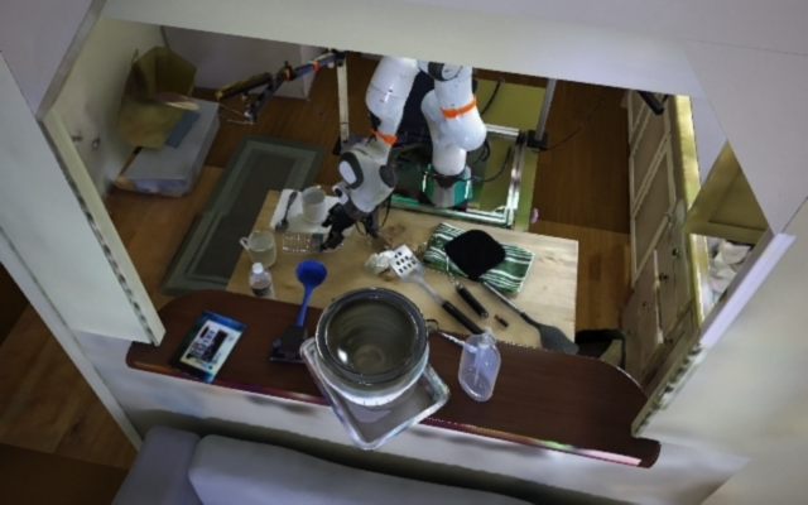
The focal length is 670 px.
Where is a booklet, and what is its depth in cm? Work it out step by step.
Location: (224, 331)
Endpoints: (187, 374), (224, 317)
Size in pixels = sqrt((224 - 187)^2 + (374 - 317)^2) = 68 px
Physical size: about 18.2 cm
Distance from the camera = focal length * physical size / size in pixels = 670 * 18.2 / 68 = 179.3 cm
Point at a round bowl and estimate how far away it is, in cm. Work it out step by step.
Location: (373, 347)
Endpoints: (329, 318), (410, 358)
Size in pixels = sqrt((410 - 329)^2 + (358 - 318)^2) = 90 px
Physical size: about 21.4 cm
Distance from the camera = focal length * physical size / size in pixels = 670 * 21.4 / 90 = 159.3 cm
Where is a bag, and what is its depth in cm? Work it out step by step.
Location: (169, 95)
Endpoints: (149, 147), (173, 52)
Size in pixels = sqrt((173 - 149)^2 + (147 - 52)^2) = 98 px
Physical size: about 51.5 cm
Distance from the camera = focal length * physical size / size in pixels = 670 * 51.5 / 98 = 352.1 cm
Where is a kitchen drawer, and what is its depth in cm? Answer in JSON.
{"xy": [669, 294], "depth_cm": 245.8}
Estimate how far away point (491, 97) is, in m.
2.74
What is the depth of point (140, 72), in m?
3.49
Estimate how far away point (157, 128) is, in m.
3.40
